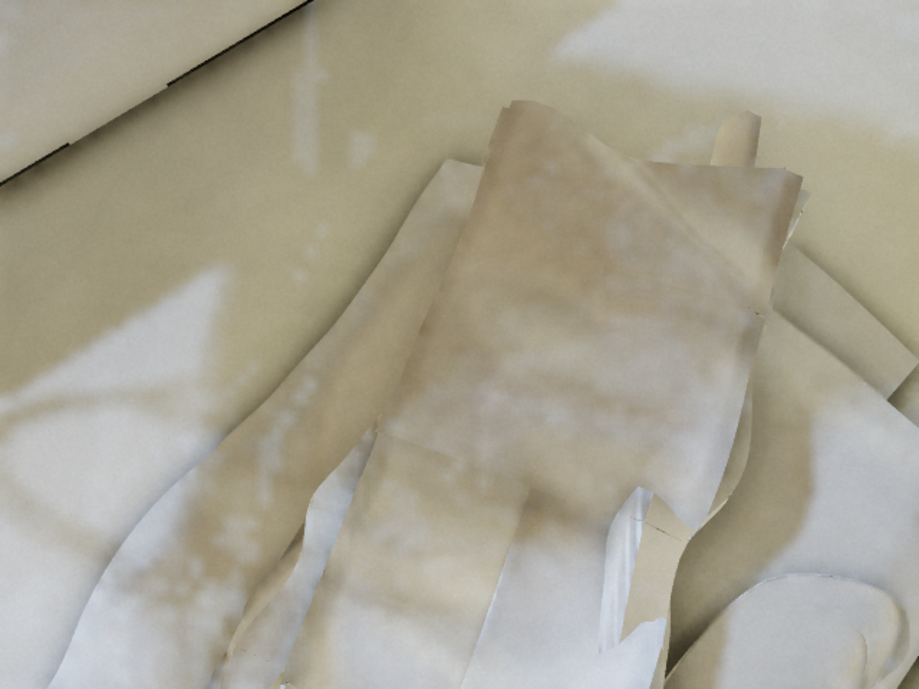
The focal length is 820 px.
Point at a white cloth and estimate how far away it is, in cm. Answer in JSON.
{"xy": [626, 391], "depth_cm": 24.9}
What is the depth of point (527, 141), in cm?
28.8
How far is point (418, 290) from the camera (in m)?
0.331
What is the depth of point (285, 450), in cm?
31.7
